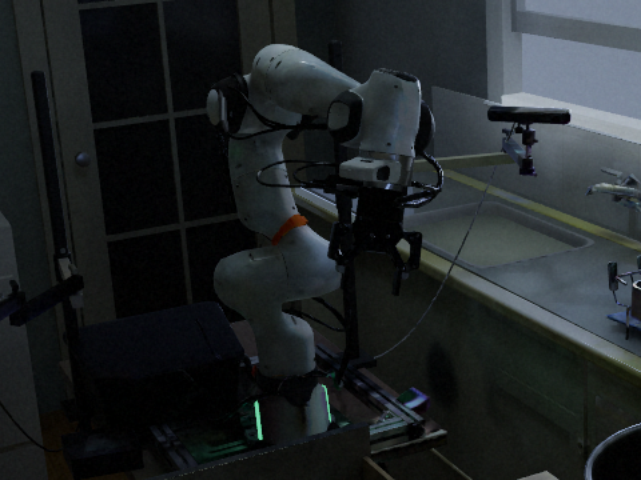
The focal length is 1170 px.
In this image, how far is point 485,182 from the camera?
3.628 meters

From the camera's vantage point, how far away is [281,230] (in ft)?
7.292

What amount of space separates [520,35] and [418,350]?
3.288 ft

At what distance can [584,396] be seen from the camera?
242.3 centimetres

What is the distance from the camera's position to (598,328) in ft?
7.992

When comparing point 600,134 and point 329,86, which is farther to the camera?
point 600,134

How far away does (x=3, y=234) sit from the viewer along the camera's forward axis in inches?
138.01

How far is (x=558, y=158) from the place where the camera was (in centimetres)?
326.9

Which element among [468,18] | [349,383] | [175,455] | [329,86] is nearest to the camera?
[329,86]

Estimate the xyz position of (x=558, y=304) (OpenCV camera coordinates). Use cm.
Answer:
(52.5, 14.3, 258.3)

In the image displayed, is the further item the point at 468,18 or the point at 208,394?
the point at 468,18

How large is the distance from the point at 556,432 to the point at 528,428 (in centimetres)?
11.4

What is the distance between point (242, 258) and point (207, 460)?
40.3 cm

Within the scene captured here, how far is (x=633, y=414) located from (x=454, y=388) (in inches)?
27.82

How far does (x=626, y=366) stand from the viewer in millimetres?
2243

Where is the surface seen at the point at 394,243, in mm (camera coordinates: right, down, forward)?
(116, 5, 1836)

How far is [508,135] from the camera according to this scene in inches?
105.57

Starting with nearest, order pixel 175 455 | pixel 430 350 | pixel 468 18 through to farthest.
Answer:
pixel 175 455, pixel 430 350, pixel 468 18

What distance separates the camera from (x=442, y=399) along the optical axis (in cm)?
301.3

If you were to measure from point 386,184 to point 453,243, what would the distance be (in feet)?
4.488

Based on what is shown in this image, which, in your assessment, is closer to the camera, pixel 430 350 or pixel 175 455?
pixel 175 455

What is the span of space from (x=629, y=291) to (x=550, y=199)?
2.442 ft

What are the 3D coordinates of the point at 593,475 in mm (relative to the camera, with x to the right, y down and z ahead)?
(254, 219, 1089)
